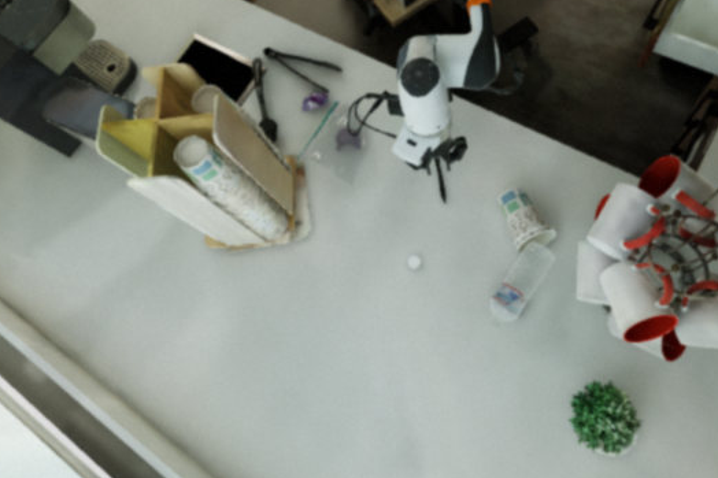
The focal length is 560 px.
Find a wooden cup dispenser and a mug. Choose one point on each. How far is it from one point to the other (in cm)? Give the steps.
Wooden cup dispenser: at (154, 171), depth ≈ 92.6 cm
Mug: at (648, 323), depth ≈ 92.9 cm
Offset across the image ≈ 86.3 cm
Depth offset = 92.9 - 92.6 = 0.3 cm
Straight-line distance = √(offset across the image² + depth offset²) = √(86.3² + 0.3²) = 86.3 cm
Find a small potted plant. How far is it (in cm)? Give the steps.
Location: (596, 418)
Opposite edges: (582, 391), (627, 451)
Apparent span = √((627 - 582)² + (451 - 391)²) = 75 px
Physical span ≈ 13.9 cm
Depth = focal length · physical span / apparent span = 560 · 13.9 / 75 = 103.8 cm
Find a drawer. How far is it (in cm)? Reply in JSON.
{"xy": [699, 13], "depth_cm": 150.6}
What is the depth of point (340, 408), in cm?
118.9
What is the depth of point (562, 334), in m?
1.160
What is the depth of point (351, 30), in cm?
255.7
